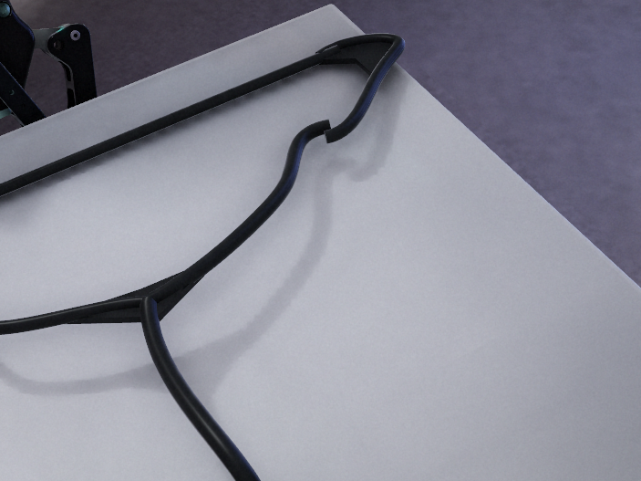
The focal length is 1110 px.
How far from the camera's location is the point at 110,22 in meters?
1.810

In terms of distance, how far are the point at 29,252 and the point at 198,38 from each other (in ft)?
4.307

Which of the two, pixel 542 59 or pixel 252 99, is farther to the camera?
pixel 542 59

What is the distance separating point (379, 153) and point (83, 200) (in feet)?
0.463

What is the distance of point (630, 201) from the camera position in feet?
4.780

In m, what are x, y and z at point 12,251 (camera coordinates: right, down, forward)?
(-0.139, 0.005, 0.494)

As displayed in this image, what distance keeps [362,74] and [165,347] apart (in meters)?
0.215

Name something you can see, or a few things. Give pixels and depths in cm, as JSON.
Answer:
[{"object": "black clothes hanger", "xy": [388, 46], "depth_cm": 56.8}]

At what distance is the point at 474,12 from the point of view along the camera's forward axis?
1.763 metres

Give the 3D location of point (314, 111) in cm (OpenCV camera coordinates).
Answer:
(-0.3, -6.4, 54.8)

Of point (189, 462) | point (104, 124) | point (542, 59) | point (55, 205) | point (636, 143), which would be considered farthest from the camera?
point (542, 59)

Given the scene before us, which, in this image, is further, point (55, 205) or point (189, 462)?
point (55, 205)

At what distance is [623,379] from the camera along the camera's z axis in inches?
16.85

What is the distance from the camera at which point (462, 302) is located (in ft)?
1.505

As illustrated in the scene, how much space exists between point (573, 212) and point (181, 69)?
0.960 metres

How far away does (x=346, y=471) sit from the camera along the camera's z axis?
1.335ft

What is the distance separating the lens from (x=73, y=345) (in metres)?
0.455

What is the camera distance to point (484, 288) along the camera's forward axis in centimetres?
46.3
